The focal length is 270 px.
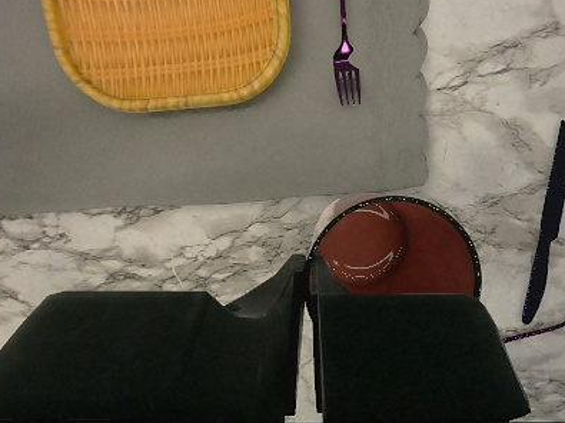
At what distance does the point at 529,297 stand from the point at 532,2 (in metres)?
0.293

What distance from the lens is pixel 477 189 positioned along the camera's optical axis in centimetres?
24.5

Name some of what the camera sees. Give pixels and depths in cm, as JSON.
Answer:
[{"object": "purple fork", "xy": [339, 66], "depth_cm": 24.7}, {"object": "knife", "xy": [551, 229], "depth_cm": 23.3}]

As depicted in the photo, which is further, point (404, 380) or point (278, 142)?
point (278, 142)

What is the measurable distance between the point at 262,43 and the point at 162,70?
0.093 m

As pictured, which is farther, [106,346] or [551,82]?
[551,82]

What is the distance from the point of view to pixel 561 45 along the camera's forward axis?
0.212 m

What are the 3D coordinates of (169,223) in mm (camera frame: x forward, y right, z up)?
(307, -108, -13)

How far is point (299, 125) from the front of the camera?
0.264 m

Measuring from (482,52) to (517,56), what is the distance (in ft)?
0.110

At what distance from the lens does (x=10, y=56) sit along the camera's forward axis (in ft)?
0.990

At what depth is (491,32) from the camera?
0.731 ft

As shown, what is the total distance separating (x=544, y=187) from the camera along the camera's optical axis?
23.2 cm

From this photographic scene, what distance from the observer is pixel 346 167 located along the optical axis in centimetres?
26.0

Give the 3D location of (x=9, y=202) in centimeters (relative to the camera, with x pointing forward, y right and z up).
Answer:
(31.6, -25.3, 0.8)

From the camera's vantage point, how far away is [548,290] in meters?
0.245

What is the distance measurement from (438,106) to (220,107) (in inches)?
8.30

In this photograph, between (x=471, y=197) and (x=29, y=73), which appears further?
(x=29, y=73)
